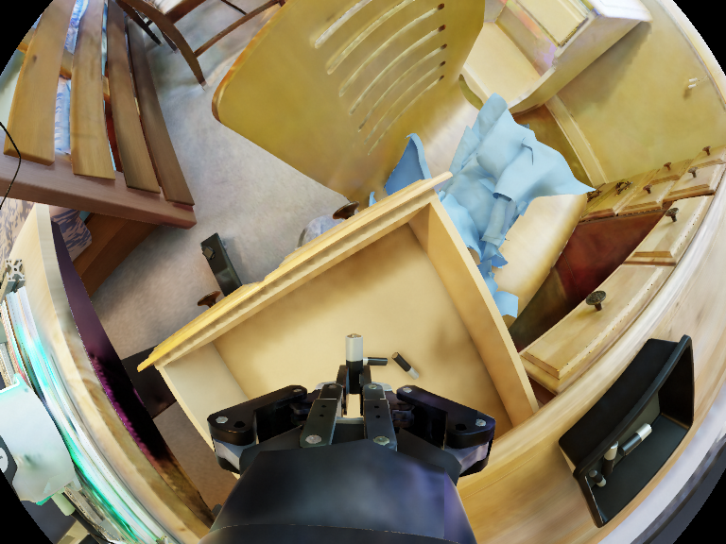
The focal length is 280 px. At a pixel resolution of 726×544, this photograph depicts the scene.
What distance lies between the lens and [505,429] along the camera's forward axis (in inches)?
14.00

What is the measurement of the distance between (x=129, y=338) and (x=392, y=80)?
1.43 meters

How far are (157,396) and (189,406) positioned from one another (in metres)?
0.18

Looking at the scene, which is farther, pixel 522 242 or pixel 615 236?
pixel 615 236

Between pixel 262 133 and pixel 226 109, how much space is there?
0.05 meters

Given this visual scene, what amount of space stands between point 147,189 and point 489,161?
2.916ft

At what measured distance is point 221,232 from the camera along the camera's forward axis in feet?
3.17

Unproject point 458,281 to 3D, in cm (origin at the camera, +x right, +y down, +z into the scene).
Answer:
(9.9, 1.0, 28.1)

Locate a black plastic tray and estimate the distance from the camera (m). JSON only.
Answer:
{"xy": [583, 447], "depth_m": 0.155}

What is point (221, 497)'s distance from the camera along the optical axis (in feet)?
3.32

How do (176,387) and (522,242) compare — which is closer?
(176,387)

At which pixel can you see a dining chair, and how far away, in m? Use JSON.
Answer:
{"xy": [169, 31], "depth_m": 0.564}

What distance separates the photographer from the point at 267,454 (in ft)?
0.20

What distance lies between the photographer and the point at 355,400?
13.85 inches

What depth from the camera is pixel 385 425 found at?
102mm

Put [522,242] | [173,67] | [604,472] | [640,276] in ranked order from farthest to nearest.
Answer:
[173,67]
[522,242]
[640,276]
[604,472]

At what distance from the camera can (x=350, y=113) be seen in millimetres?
309

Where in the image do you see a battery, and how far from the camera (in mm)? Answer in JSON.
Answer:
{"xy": [635, 438], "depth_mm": 172}

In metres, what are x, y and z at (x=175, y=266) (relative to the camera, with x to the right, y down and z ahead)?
(-0.755, -0.021, 0.973)

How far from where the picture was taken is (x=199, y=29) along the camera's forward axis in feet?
3.06
